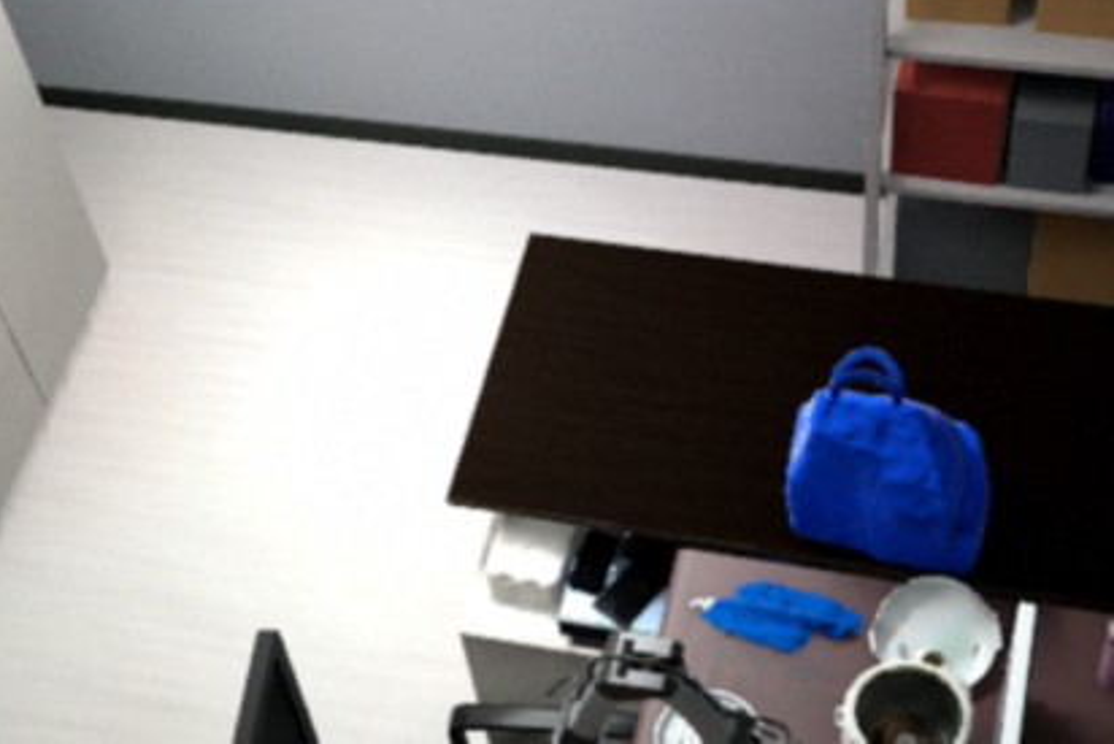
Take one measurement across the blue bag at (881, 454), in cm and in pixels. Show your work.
Actual size ≈ 33.8 cm
Endpoints: (795, 436), (986, 478)
Apparent size = sqrt((986 - 795)^2 + (478 - 436)^2) = 196 px
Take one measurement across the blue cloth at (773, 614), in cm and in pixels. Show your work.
Actual size ≈ 25.7 cm
Endpoints: (708, 597), (848, 635)
Apparent size = sqrt((848 - 708)^2 + (635 - 597)^2) = 145 px
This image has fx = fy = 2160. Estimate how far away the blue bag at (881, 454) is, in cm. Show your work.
Distance = focal length * actual size / apparent size = 2160 * 33.8 / 196 = 372.5 cm
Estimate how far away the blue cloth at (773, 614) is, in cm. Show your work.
Distance = focal length * actual size / apparent size = 2160 * 25.7 / 145 = 382.8 cm
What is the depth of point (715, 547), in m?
3.970
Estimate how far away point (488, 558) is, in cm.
414.0
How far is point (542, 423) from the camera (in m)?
4.164
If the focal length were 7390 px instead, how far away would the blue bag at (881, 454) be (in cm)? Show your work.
Distance = focal length * actual size / apparent size = 7390 * 33.8 / 196 = 1274.4 cm
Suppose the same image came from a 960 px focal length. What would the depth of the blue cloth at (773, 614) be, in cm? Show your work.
Distance = focal length * actual size / apparent size = 960 * 25.7 / 145 = 170.2 cm
